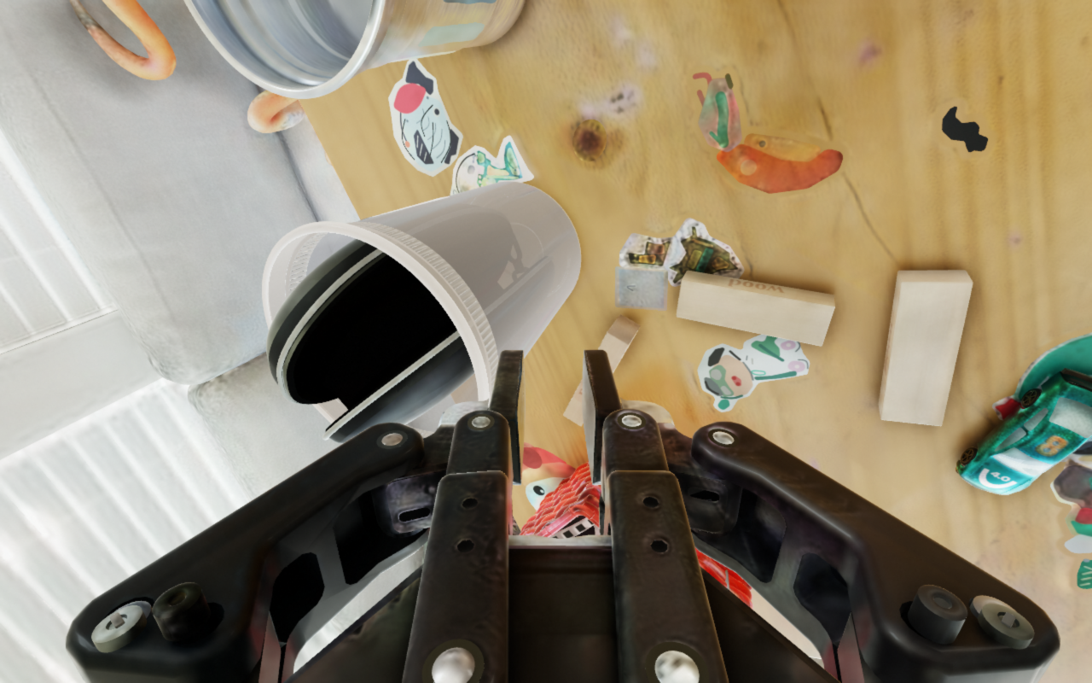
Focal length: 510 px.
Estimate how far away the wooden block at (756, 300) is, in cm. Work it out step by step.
Real size ≈ 2.6 cm
Edge pixels: (751, 331), (760, 282)
Size in the image = √((760 - 751)² + (331 - 282)²) = 50 px
Depth = focal length × real size / size in the image = 510 × 2.6 / 50 = 26.5 cm
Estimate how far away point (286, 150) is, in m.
1.098
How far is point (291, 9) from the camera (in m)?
0.210
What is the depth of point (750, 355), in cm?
28.8
